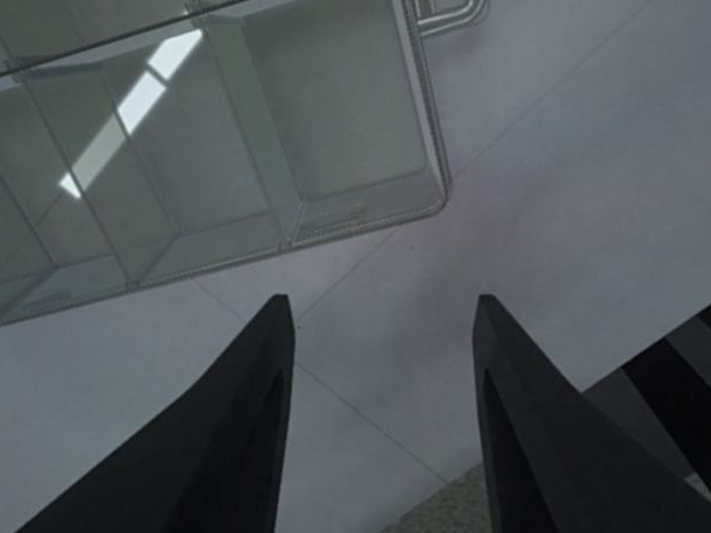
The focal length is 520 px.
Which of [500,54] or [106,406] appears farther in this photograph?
[106,406]

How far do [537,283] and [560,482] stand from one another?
14.4 centimetres

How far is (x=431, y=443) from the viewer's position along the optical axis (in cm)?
23.0

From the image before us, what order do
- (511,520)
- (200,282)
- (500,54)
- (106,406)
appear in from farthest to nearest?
(106,406) → (200,282) → (500,54) → (511,520)

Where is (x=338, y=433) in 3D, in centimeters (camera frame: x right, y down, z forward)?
(-0.7, 7.4, 23.0)

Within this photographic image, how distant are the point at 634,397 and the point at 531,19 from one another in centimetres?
64.6

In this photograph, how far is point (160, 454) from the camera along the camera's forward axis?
2.48 inches

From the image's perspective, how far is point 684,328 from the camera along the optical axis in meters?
0.619

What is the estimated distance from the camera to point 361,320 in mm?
206

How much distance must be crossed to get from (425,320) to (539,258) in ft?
0.163

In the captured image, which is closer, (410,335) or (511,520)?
(511,520)

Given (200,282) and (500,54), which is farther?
(200,282)

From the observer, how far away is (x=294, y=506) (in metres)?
0.249

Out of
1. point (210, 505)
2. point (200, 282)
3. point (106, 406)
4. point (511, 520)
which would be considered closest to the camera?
point (210, 505)

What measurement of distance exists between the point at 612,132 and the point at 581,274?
2.08 inches

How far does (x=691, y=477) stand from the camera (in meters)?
1.028

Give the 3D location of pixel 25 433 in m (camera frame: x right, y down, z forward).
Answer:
(-0.145, 0.074, 0.237)

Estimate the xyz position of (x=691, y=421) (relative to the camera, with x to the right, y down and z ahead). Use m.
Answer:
(0.275, 0.127, 0.407)

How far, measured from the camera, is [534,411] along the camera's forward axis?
69mm

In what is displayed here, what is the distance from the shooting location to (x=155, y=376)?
22.1 centimetres

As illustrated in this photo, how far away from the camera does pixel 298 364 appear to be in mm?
216

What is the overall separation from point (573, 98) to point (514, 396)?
0.415ft

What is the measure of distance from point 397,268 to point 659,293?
0.102 metres
